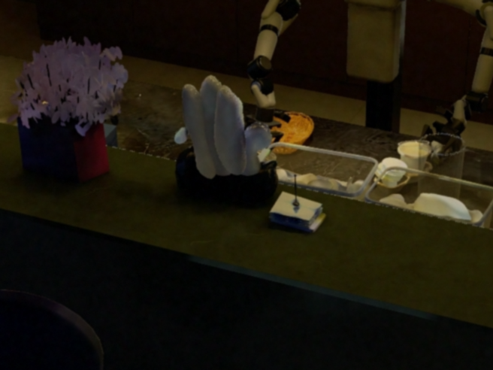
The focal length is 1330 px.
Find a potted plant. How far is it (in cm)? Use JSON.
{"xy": [42, 127], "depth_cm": 373.2}
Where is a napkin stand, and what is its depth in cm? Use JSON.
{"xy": [291, 206], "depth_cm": 359.1}
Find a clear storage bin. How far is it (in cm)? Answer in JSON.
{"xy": [473, 198], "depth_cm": 380.8}
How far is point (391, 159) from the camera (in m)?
4.095
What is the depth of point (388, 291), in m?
3.313
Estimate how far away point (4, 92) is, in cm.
468.6
